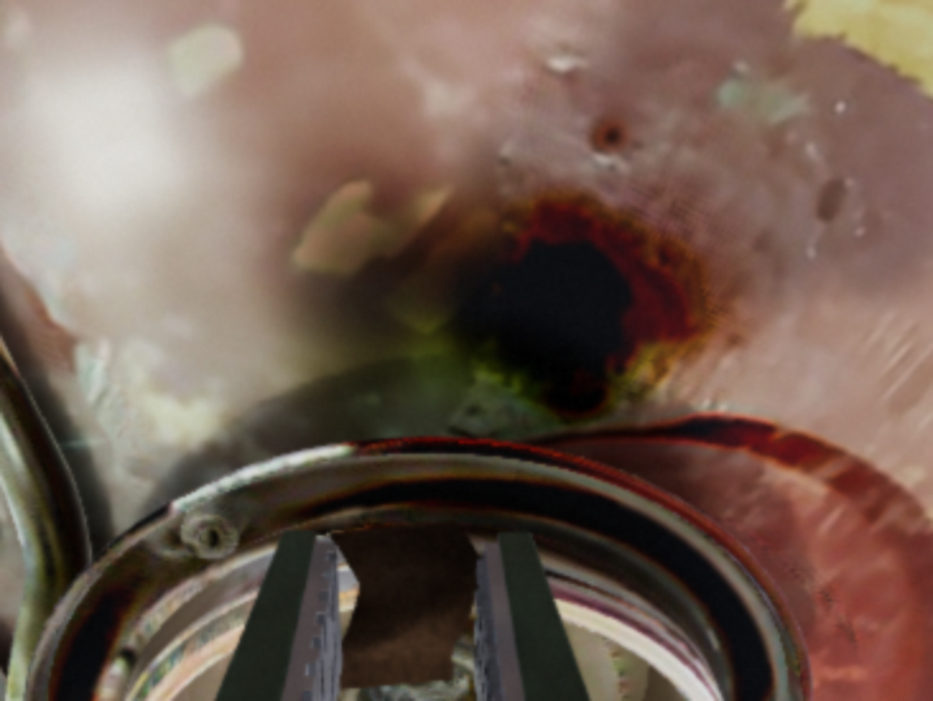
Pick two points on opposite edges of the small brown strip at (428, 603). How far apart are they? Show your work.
Actual size ≈ 1.7 cm
Edge pixels: (354, 608), (473, 600)
Size in the image = √((473 - 354)² + (608 - 600)²) = 119 px
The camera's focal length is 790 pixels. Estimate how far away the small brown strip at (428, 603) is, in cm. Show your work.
Depth = focal length × actual size / size in the image = 790 × 1.7 / 119 = 11.3 cm
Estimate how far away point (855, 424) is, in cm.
19.0
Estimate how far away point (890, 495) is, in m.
0.200
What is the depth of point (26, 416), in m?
0.172
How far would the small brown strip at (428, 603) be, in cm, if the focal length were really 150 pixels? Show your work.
Depth = focal length × actual size / size in the image = 150 × 1.7 / 119 = 2.1 cm
